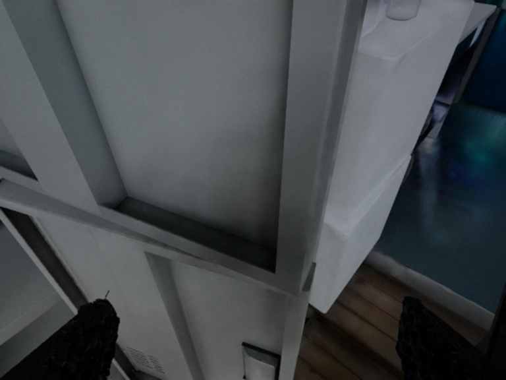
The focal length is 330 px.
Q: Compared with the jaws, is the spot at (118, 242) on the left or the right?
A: Left.
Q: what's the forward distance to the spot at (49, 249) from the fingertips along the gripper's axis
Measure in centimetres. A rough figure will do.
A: About 18 centimetres.
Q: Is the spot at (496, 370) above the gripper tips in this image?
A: Nope.
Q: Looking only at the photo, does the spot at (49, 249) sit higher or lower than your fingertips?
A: Higher.
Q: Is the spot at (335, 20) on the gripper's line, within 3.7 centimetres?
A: Nope.
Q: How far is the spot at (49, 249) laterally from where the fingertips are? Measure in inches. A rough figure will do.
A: Left by 8 inches.
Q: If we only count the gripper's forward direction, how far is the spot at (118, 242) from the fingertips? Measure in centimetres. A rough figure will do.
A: About 11 centimetres.
